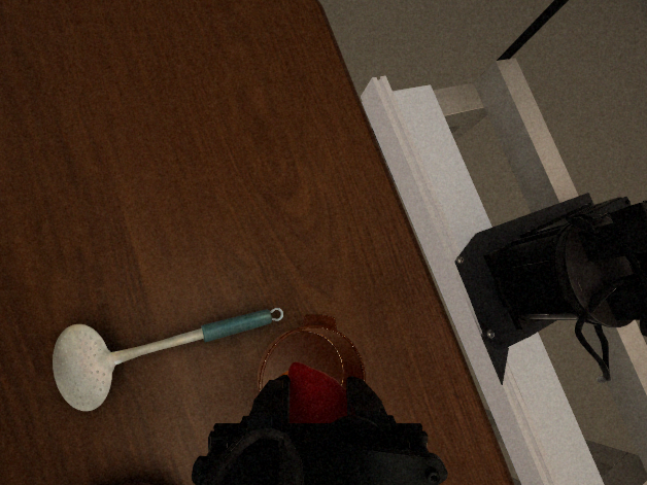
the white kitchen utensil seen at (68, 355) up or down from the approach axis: up
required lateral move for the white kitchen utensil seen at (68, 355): left
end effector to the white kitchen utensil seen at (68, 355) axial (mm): 28
